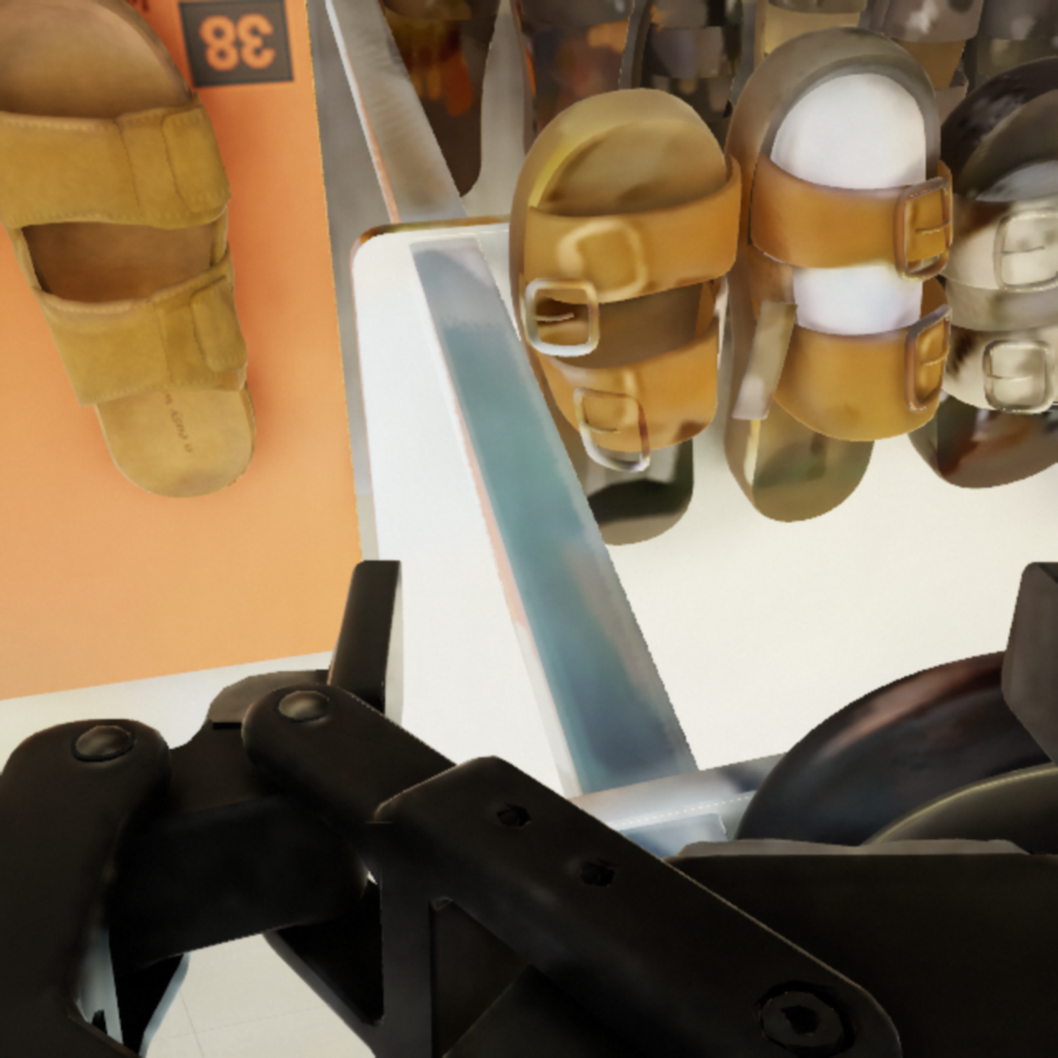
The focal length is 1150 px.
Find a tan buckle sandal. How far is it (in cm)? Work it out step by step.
Location: (624, 314)
Edges: (512, 305), (723, 326)
Size in the image = sqrt((723 - 512)**2 + (326 - 305)**2) = 212 px
True size ~ 9.9 cm
Depth = focal length * true size / size in the image = 1150 * 9.9 / 212 = 53.7 cm
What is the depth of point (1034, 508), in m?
0.760
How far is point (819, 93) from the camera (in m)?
0.490
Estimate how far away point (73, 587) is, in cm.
63.9
